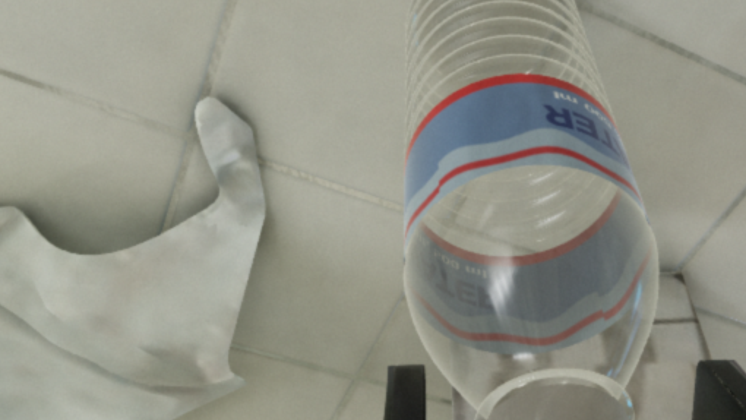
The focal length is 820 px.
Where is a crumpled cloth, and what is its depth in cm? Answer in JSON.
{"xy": [56, 400], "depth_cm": 40.6}
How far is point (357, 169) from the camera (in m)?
0.339
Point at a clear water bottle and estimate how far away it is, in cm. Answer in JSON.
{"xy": [493, 103], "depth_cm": 19.7}
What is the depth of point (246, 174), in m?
0.334
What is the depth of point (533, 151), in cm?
18.0
